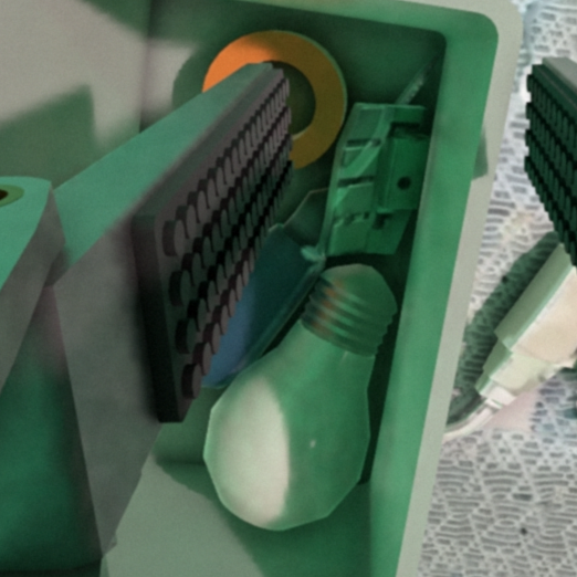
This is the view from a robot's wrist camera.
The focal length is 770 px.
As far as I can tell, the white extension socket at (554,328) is 226 mm from the camera.
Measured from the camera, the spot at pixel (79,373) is 57 mm away.
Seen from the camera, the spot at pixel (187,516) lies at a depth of 251 mm.
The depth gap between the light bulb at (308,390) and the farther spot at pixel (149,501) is 36 mm.
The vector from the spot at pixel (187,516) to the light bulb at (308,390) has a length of 62 mm.
